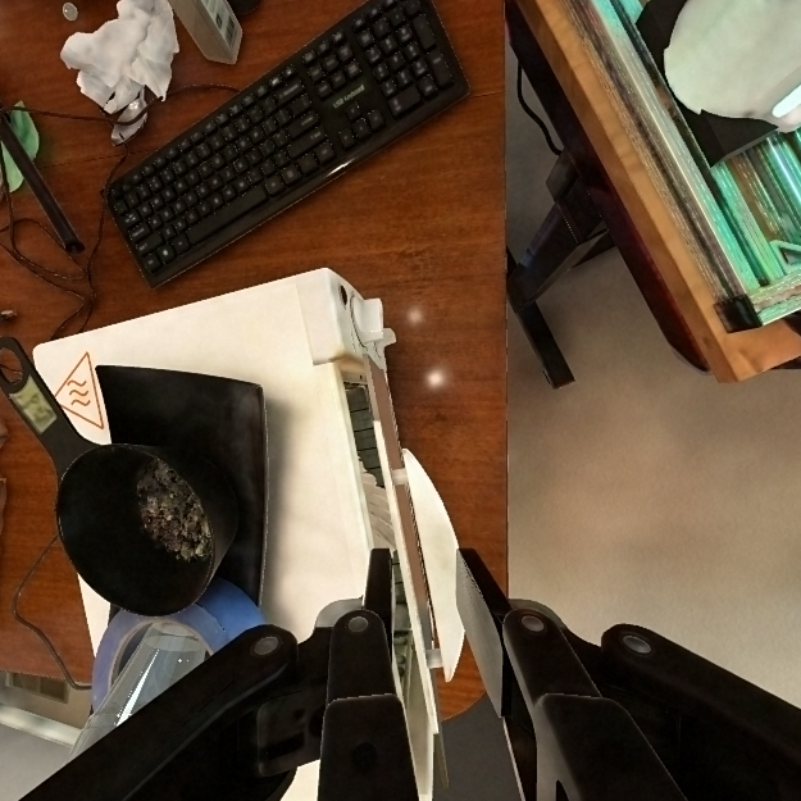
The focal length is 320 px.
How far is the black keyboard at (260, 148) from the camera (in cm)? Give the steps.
Real size ~ 45.1 cm
Edges: (123, 237), (444, 29)
Apparent size = sqrt((444 - 123)**2 + (237 - 29)**2) = 382 px
Distance from the camera = focal length * real size / apparent size = 320 * 45.1 / 382 = 37.8 cm
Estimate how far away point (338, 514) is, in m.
0.198
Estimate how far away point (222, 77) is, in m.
0.405
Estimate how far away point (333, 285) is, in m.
0.201
